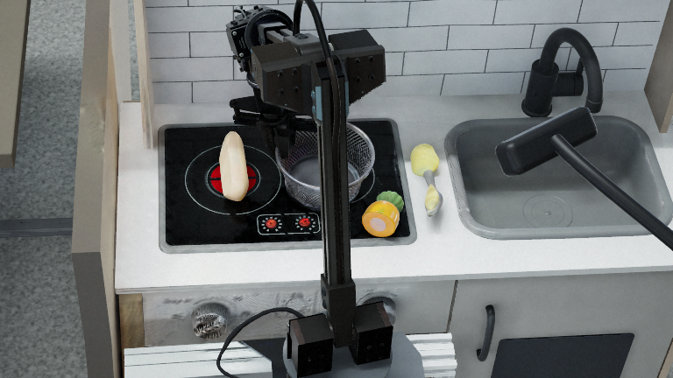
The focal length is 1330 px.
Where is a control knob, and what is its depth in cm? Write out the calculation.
Position in the image: (204, 317)
Opposite edges: (192, 322), (226, 322)
Size in the image = 226 - 192 = 34 px
Actual size ≈ 3.7 cm
Depth = focal length * actual size / size in the image = 1330 * 3.7 / 34 = 144.7 cm
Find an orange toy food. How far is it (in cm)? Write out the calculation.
Position in the image: (377, 217)
Opposite edges: (372, 235), (394, 191)
Size in the image = sqrt((394 - 372)^2 + (235 - 191)^2) = 49 px
Actual size ≈ 5.3 cm
Depth = focal length * actual size / size in the image = 1330 * 5.3 / 49 = 143.9 cm
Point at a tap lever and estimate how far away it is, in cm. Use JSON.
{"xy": [578, 73], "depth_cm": 155.2}
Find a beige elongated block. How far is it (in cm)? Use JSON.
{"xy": [236, 170], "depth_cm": 144.7}
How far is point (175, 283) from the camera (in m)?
1.38
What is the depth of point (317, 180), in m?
1.48
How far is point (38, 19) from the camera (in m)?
2.70
